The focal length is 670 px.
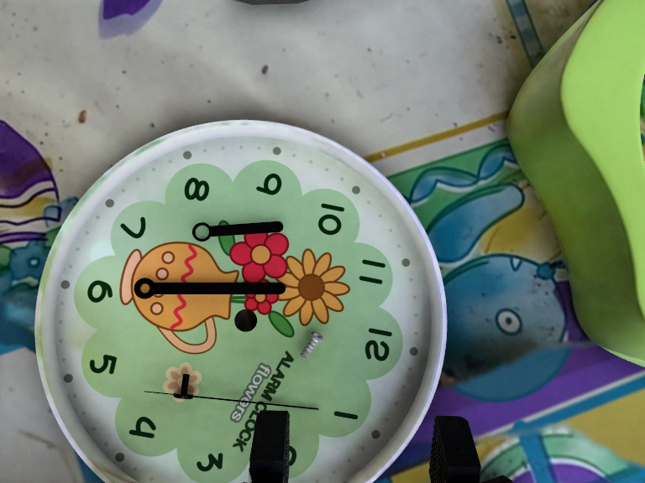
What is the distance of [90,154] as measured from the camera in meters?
0.219

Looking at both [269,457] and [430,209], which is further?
[430,209]

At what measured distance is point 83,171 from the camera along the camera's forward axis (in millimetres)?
219

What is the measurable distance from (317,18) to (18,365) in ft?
0.496

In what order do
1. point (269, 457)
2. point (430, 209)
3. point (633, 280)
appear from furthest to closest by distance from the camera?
point (430, 209) > point (633, 280) > point (269, 457)

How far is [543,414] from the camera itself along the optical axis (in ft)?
0.730

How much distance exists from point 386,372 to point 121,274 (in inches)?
3.44

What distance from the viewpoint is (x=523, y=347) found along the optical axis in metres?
0.225

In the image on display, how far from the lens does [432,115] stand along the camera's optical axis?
0.232 meters

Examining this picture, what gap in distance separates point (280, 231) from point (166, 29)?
3.14 inches

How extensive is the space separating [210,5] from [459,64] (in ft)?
0.290

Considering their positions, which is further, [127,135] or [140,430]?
[127,135]

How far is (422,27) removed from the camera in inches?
9.23

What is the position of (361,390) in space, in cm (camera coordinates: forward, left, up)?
(20.7, -1.2, -4.6)

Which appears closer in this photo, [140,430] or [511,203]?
[140,430]

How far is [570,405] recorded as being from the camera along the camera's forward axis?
0.223 metres

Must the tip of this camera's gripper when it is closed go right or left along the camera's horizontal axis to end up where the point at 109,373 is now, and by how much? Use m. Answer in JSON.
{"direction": "left", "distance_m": 0.074}

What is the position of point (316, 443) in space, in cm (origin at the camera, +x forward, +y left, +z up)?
(20.4, 0.2, -6.2)

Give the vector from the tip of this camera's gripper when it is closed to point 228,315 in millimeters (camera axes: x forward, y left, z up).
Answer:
(42, 39, 29)

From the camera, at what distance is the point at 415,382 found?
0.209 metres

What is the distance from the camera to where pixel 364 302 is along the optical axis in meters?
0.211

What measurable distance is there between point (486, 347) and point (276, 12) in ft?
0.442

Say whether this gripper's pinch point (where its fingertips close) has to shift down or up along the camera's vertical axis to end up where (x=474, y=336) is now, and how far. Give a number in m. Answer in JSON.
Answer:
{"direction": "up", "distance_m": 0.020}

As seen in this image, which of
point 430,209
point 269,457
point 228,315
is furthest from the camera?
point 430,209

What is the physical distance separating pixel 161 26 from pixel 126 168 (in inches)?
2.19

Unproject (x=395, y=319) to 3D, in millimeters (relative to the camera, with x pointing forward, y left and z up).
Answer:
(211, -23, -25)

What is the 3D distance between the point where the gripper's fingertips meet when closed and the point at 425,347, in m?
0.055
